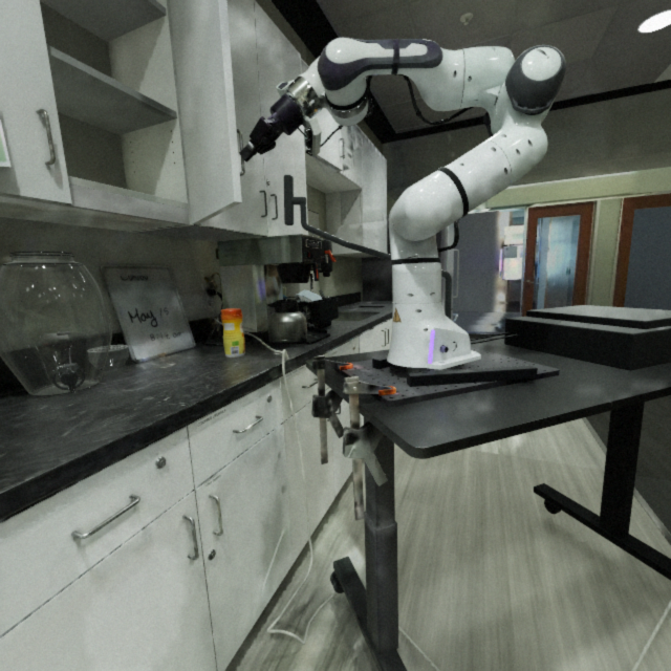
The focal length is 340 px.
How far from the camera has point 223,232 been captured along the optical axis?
1326 mm

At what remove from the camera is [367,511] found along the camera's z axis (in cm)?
84.8

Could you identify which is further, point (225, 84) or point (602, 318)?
point (602, 318)

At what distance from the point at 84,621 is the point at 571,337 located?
1.223 metres

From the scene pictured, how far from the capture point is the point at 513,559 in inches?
51.48

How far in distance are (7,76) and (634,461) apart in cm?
197.5

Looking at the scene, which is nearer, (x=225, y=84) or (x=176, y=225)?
(x=225, y=84)

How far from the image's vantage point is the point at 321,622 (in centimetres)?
109.6

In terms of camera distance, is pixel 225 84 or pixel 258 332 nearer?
pixel 225 84

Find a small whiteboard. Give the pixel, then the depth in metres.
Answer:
(137, 302), 1.237 metres

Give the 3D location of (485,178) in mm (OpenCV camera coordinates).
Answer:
(307, -320, 690)

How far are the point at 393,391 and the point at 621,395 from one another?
17.15 inches

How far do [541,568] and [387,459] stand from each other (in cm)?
99.4

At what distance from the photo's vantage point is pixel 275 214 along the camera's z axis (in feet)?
5.064

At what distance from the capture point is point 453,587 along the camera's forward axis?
119.9 cm

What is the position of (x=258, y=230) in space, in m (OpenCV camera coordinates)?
(-0.326, -0.446, 1.435)

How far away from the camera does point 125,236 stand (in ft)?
4.029

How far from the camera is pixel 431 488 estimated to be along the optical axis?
1760 millimetres

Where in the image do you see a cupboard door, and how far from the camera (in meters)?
[219, 164], 0.863 meters

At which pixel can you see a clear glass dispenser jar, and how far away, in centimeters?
[50,340], 80.1 centimeters
